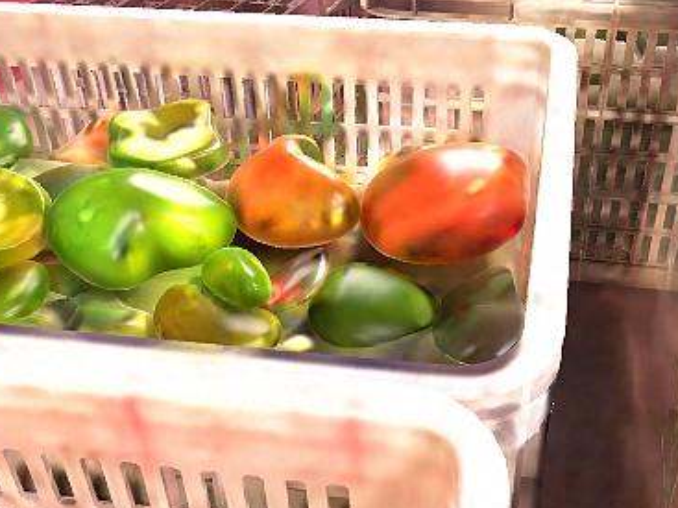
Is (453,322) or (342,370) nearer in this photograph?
(342,370)

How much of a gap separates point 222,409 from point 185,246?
18.7cm

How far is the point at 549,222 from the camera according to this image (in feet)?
1.264

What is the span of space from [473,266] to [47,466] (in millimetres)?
261

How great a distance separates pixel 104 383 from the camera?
1.025ft

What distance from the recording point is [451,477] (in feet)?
0.922

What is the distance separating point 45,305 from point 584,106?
0.471 m

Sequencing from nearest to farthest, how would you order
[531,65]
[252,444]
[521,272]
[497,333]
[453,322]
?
[252,444], [497,333], [453,322], [531,65], [521,272]

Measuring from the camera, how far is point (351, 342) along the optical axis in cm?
43.2

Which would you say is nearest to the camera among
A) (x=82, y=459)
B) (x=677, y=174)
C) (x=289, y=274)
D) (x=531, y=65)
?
(x=82, y=459)

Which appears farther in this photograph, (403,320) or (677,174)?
(677,174)

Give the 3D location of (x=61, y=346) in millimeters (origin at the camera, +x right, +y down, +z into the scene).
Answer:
(-106, 36, 335)

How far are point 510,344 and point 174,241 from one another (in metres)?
0.201

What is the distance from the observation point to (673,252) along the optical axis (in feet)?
2.516

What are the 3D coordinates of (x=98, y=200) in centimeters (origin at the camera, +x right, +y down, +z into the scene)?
(-12.8, -2.8, 46.8)

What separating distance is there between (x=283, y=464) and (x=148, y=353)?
2.61 inches

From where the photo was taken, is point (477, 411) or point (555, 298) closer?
point (477, 411)

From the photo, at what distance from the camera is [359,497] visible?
31.7cm

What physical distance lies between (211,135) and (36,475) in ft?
0.933

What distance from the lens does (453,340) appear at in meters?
0.399

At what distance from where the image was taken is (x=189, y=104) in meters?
0.611

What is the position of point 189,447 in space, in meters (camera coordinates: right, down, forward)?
(-0.055, 0.072, 0.320)

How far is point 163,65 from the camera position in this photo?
63.2 cm
